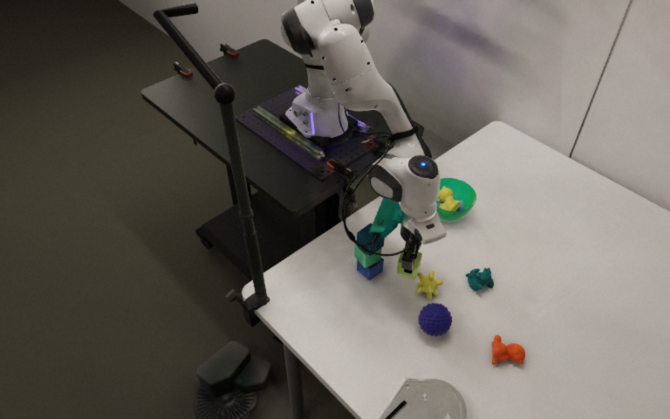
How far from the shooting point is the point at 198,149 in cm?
314.1

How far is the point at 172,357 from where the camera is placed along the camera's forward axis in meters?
2.21

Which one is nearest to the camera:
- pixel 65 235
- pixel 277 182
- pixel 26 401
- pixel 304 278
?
pixel 304 278

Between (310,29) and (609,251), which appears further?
(609,251)

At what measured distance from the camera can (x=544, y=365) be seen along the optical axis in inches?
53.99

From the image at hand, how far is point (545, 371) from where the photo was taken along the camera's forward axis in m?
1.36

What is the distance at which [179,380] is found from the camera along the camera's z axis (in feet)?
7.01

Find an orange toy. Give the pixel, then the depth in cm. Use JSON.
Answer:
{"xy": [516, 350], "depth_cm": 135.7}

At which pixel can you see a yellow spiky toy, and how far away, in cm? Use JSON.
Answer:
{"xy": [428, 285], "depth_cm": 148.8}

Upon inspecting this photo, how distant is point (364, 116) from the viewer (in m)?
1.94

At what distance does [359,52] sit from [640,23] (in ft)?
3.00

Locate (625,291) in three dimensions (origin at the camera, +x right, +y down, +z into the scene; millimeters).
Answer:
(812, 230, 1531)

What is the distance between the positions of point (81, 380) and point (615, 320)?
1.90 metres

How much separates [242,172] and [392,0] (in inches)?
54.56

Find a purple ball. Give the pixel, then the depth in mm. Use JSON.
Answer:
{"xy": [434, 321], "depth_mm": 1374}

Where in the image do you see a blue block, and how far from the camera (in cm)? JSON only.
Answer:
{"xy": [369, 272], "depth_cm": 153.0}

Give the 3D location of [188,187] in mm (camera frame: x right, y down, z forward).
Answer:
(-777, -118, 2917)

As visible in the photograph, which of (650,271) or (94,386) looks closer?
(650,271)

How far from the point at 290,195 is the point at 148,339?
1054mm

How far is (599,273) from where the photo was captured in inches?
62.08

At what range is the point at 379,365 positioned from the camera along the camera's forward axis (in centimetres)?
137.0
